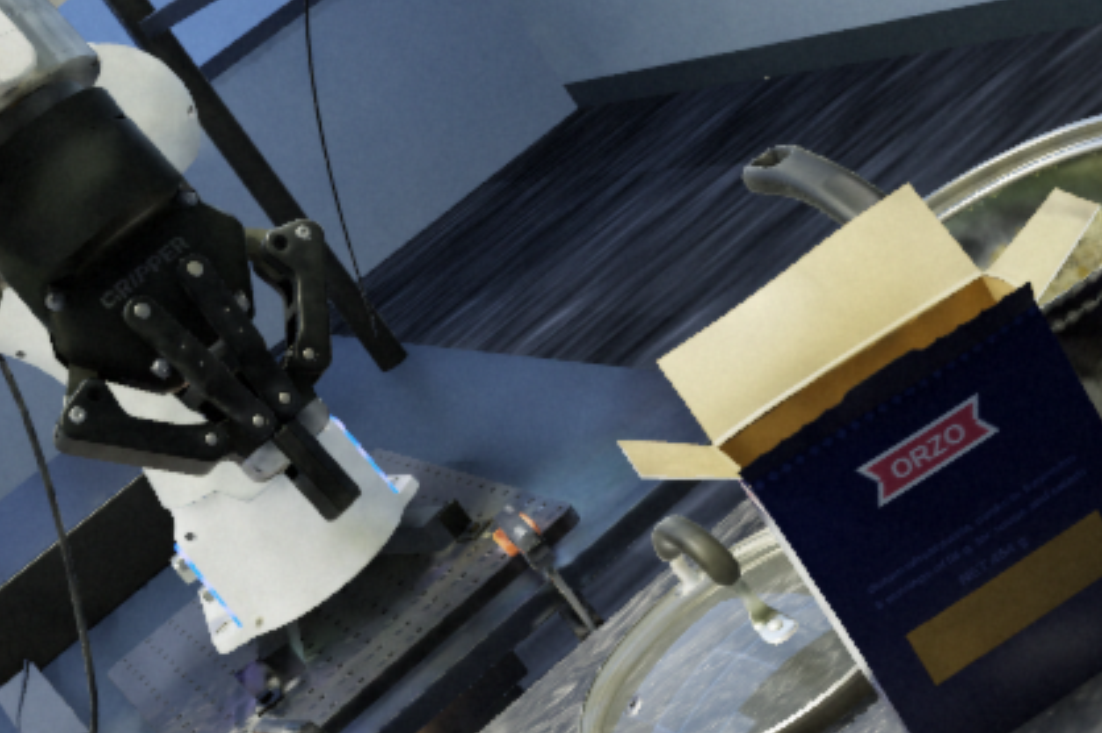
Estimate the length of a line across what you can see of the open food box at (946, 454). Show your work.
Physical span: about 17.1 cm
Opposite edges: (809, 251), (1094, 674)
Apparent span = sqrt((1094 - 809)^2 + (674 - 251)^2) = 510 px
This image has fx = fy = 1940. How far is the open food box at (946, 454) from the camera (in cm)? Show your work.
Depth = focal length * physical span / apparent span = 1940 * 17.1 / 510 = 65.0 cm
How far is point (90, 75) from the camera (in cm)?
71.7
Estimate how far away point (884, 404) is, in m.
0.607
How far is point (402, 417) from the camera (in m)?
1.813
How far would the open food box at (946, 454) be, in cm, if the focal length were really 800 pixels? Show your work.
Depth = focal length * physical span / apparent span = 800 * 17.1 / 510 = 26.8 cm
